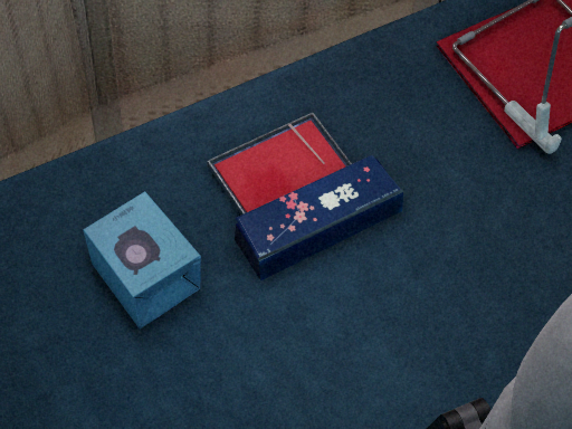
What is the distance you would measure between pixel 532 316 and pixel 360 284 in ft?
0.555

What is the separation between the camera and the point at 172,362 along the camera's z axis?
999 millimetres

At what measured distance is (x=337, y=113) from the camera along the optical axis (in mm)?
1158

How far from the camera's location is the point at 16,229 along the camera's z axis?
105.9 centimetres

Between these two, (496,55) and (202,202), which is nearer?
(202,202)

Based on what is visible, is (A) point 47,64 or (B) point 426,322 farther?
(A) point 47,64

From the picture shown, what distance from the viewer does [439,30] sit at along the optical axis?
4.025ft

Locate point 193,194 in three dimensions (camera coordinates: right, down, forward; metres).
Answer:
(-0.093, -0.020, 1.093)

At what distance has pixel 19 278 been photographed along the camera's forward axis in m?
1.032

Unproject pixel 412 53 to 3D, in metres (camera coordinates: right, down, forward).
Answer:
(0.141, -0.180, 1.207)

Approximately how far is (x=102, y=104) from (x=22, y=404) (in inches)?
31.30

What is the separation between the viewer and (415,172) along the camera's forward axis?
1126mm

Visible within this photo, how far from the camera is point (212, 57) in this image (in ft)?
5.262

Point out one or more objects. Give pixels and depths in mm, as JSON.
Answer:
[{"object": "light blue box", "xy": [129, 239], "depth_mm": 982}, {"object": "dark blue box", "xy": [265, 246], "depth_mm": 1027}]

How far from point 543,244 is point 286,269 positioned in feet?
0.861

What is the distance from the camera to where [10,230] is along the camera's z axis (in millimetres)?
1058

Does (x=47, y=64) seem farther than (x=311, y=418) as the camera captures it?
Yes

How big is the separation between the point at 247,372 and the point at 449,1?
516mm
